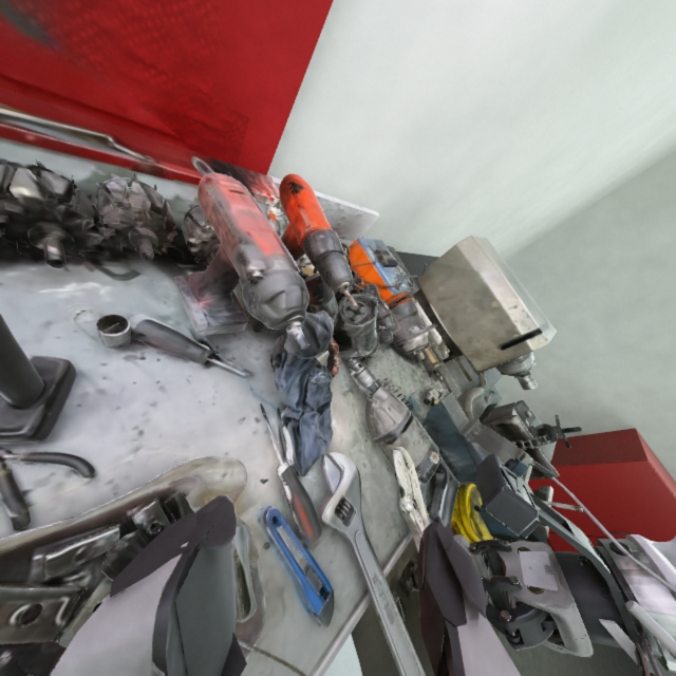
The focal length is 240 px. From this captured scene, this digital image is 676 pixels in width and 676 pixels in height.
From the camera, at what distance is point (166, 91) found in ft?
1.02

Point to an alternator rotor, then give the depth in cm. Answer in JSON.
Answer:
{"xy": [44, 199], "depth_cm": 25.7}

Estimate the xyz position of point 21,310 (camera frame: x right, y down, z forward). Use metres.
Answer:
(-0.364, -0.032, 0.271)

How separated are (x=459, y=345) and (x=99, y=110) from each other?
81.6cm

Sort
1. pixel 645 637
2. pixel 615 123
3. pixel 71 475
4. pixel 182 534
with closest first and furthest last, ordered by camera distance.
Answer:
pixel 182 534 → pixel 645 637 → pixel 71 475 → pixel 615 123

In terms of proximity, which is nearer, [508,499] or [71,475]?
[508,499]

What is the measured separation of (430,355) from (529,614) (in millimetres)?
524

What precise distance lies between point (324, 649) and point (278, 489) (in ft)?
0.60

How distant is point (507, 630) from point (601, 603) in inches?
3.06

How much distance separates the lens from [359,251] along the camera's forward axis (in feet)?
2.08

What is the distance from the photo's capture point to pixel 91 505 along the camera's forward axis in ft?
0.77

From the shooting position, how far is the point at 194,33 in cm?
28.0

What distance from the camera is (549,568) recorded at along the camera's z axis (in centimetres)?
22.5

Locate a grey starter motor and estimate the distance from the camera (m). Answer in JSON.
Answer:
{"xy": [409, 337], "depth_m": 0.586}

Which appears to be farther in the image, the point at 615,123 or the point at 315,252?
the point at 615,123

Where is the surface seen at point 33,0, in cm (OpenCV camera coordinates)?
(-28.9, -32.0, 22.3)

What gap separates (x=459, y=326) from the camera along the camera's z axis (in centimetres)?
66.1

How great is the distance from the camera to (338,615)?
30.7 cm

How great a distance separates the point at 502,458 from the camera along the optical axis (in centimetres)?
44.2

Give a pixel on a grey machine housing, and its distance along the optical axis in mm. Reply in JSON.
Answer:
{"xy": [491, 305], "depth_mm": 600}

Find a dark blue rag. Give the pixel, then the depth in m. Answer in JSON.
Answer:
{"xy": [307, 414], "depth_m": 0.399}
